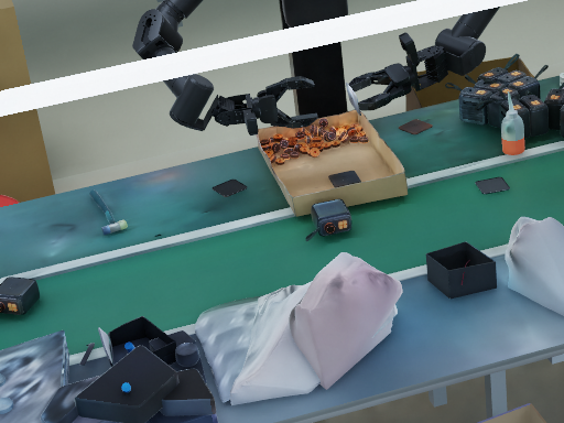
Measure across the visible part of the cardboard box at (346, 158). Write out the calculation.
Actual span ≈ 33.3 cm
Endpoints: (272, 174), (392, 149)
Apparent span = √((392 - 272)² + (174 - 149)²) = 123 px
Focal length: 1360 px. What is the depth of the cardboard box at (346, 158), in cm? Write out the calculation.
Depth = focal length · actual span / apparent span = 1360 · 33.3 / 123 = 368.2 cm
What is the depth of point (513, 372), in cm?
401.3
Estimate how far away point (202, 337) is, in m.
3.033
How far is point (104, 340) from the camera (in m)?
2.944
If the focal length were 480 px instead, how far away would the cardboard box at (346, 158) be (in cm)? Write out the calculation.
Depth = focal length · actual span / apparent span = 480 · 33.3 / 123 = 130.0 cm
